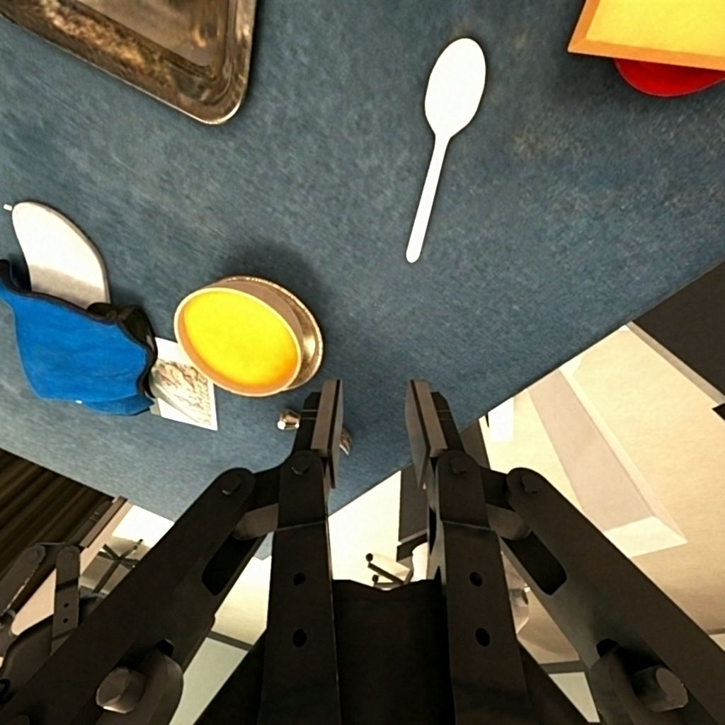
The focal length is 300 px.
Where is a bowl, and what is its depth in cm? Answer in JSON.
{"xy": [250, 355], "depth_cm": 29.7}
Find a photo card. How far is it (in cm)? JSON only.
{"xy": [185, 393], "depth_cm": 40.4}
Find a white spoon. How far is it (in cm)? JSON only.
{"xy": [466, 66], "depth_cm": 18.8}
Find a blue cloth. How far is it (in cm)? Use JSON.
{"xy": [103, 347], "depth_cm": 33.5}
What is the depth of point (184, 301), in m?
0.254
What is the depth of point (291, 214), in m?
0.259
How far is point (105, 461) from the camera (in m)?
0.541
